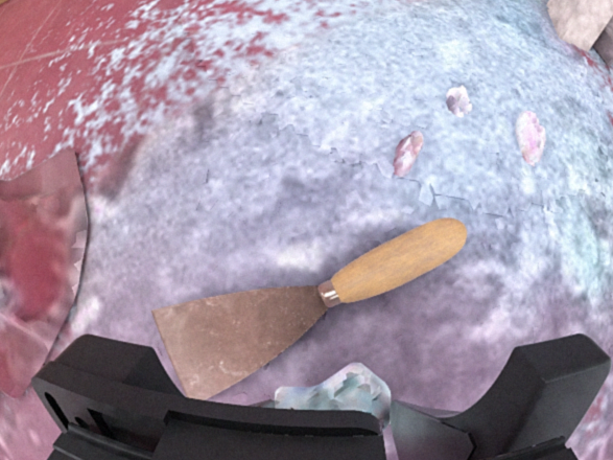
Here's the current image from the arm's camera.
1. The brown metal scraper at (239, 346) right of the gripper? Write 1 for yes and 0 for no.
0
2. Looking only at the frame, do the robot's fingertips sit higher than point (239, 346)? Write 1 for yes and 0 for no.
0
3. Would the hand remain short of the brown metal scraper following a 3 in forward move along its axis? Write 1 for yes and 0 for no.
0
